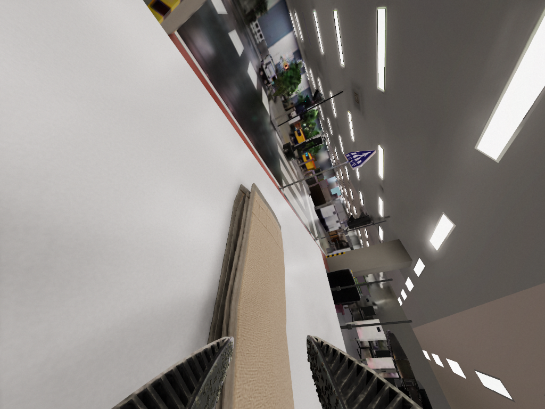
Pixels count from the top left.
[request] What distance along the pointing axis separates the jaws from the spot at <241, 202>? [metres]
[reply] 0.190
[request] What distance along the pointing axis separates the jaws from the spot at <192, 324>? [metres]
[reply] 0.057
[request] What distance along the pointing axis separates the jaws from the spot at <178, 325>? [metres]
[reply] 0.046
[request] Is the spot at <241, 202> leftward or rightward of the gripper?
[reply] left
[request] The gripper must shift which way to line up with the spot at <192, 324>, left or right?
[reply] left
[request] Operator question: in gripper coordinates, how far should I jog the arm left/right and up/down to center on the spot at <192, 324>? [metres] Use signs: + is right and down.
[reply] -0.071, 0.033
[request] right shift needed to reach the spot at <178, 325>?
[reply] no
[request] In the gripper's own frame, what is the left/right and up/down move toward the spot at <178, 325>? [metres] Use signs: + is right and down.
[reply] -0.078, 0.026
